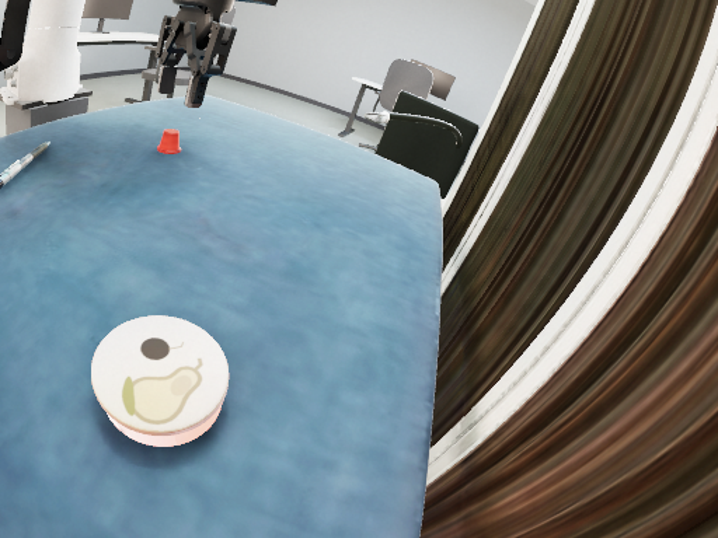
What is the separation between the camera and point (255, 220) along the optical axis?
33.3cm

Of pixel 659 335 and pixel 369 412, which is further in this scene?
pixel 659 335

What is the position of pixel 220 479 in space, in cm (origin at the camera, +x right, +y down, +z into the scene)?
(-6.4, 9.8, 13.5)

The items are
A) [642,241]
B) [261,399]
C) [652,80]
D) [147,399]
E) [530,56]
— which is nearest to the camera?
[147,399]

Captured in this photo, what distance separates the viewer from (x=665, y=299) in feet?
0.769

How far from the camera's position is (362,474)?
0.164 m

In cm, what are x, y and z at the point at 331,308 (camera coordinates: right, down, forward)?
(-2.1, 3.0, 26.7)

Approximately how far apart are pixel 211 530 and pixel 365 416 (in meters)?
0.110

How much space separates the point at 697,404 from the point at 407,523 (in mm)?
236

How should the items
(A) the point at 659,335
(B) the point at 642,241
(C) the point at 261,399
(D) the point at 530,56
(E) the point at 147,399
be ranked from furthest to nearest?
(D) the point at 530,56
(B) the point at 642,241
(A) the point at 659,335
(C) the point at 261,399
(E) the point at 147,399

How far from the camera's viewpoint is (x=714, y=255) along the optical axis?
0.187m

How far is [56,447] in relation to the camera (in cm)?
10.7

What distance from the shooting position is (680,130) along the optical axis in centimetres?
23.2

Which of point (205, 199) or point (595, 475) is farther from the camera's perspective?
point (205, 199)

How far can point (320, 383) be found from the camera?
0.676ft

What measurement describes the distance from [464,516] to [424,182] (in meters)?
0.583

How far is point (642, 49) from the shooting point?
1.044 ft

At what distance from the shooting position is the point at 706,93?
0.651ft

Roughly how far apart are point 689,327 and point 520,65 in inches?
43.31

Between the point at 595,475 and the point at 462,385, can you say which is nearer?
the point at 595,475

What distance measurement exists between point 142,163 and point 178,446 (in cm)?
34.2

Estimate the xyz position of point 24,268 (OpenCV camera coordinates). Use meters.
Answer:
(-0.239, -0.001, 0.171)

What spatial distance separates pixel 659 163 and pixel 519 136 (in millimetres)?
523
